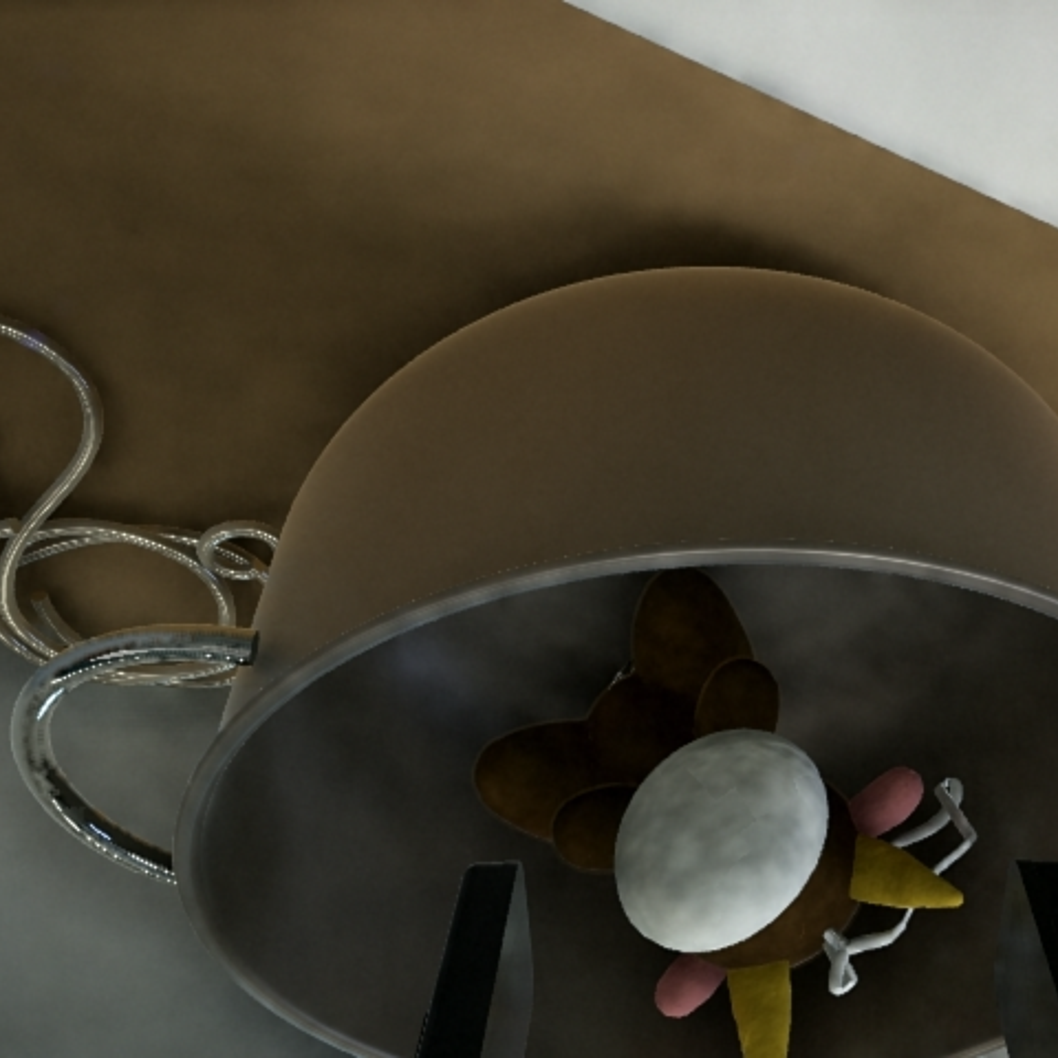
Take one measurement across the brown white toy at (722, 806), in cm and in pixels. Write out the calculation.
True span ≈ 5.2 cm
Edges: (604, 688), (864, 949)
Apparent span = √((864 - 604)² + (949 - 688)²) = 368 px
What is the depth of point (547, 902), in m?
0.201
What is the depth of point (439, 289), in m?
0.162
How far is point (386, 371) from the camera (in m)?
0.170
